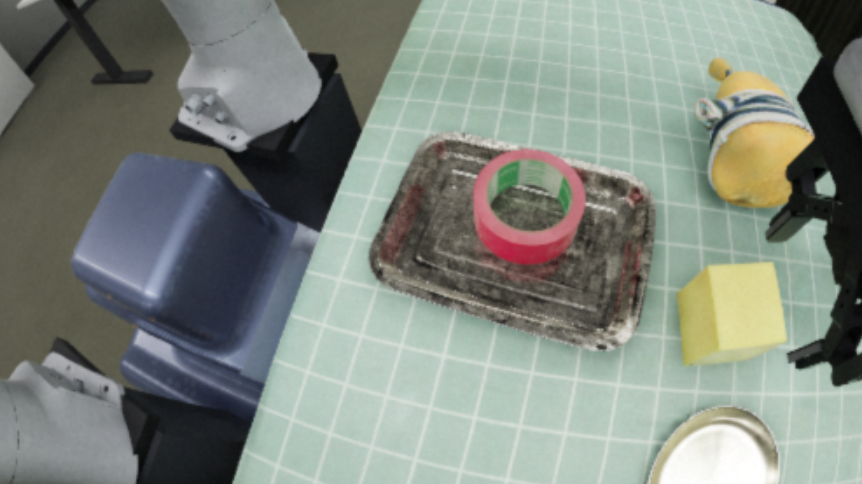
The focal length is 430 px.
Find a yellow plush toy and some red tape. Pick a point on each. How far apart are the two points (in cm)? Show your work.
Yellow plush toy: pixel (759, 159), depth ≈ 30.5 cm
Red tape: pixel (544, 243), depth ≈ 34.6 cm
Gap across the image ≈ 21.9 cm
Depth gap = 34.6 - 30.5 = 4.1 cm
Total distance = sqrt(gap across the image^2 + depth gap^2) = sqrt(21.9^2 + 4.1^2) = 22.3 cm
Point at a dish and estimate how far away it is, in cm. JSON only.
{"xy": [726, 448], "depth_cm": 25.7}
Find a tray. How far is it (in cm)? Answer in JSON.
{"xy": [434, 268], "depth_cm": 39.6}
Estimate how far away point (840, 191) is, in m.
0.107
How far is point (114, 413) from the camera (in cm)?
31.4
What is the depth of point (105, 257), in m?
0.421
